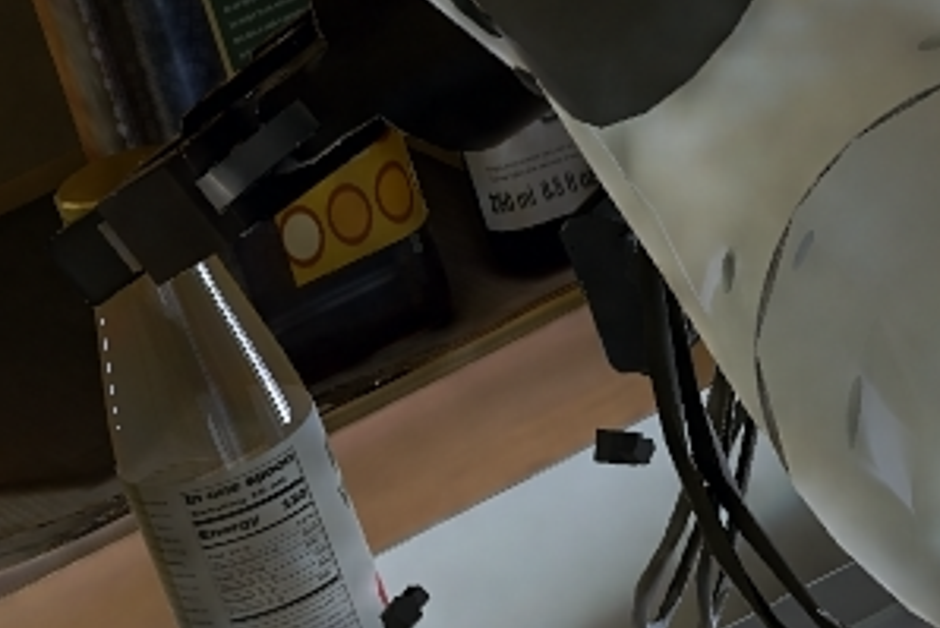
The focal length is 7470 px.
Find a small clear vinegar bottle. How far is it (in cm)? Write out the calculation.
Location: (212, 474)
Edge pixels: (155, 566), (346, 494)
Size in the image = sqrt((346 - 155)^2 + (566 - 494)^2) = 204 px
Real size: about 5.4 cm
Distance from the camera = focal length * real size / size in the image = 7470 * 5.4 / 204 = 197.7 cm
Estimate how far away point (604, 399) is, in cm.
215.7
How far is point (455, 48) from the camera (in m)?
1.821
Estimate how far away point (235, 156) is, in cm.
184.7
